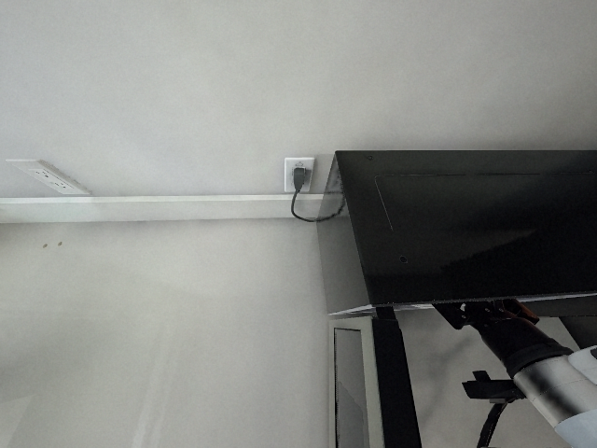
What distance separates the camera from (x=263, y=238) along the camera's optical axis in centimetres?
57.4

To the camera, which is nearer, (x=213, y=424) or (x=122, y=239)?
(x=213, y=424)

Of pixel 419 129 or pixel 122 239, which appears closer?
pixel 419 129

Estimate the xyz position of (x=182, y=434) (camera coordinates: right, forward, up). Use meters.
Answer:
(-0.231, 0.355, -0.419)

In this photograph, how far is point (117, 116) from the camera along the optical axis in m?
0.322

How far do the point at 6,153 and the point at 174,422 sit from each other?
2.170ft

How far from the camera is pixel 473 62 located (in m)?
0.280

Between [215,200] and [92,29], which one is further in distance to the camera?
[215,200]

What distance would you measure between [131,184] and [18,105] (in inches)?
7.79

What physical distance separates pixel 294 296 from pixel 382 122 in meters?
0.462

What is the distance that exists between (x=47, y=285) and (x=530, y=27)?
3.662 feet

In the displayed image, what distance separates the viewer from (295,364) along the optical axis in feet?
1.370

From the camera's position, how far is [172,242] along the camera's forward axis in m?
0.554

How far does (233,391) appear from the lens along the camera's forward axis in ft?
1.278

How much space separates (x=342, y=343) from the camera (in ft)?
1.020

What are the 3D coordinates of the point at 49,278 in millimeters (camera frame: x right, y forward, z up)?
(-679, 486, -149)

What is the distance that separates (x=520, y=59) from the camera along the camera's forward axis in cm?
28.0
